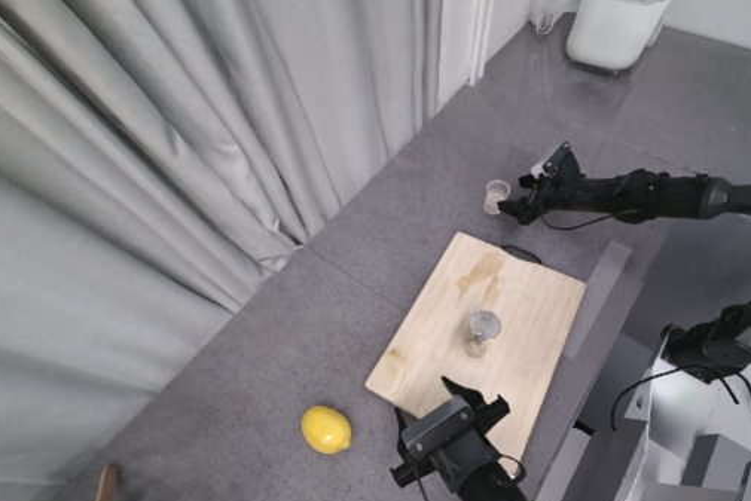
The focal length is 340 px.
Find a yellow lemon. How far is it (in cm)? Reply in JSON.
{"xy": [316, 428], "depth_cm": 52.2}
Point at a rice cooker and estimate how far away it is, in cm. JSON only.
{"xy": [613, 42], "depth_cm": 87.5}
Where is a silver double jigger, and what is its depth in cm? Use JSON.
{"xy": [481, 329], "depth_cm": 55.0}
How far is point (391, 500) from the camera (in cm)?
52.9
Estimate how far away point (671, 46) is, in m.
0.976
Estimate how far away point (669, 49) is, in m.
0.971
